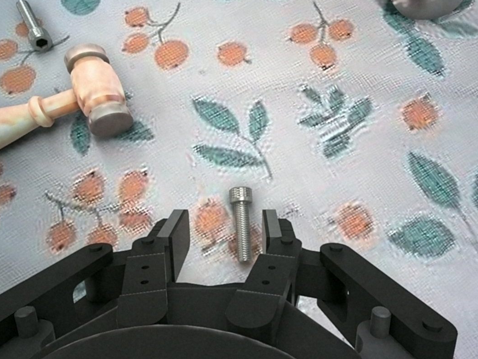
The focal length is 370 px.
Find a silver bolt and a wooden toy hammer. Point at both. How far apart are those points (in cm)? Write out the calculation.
Silver bolt: pixel (241, 200), depth ~ 24.5 cm
Wooden toy hammer: pixel (99, 98), depth ~ 25.2 cm
Difference across the image ~ 12.0 cm
Depth difference = 25.2 - 24.5 = 0.7 cm
Straight-line distance = sqrt(difference across the image**2 + depth difference**2) = sqrt(12.0**2 + 0.7**2) = 12.0 cm
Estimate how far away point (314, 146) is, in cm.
27.1
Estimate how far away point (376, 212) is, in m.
0.254
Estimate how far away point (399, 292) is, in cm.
11.1
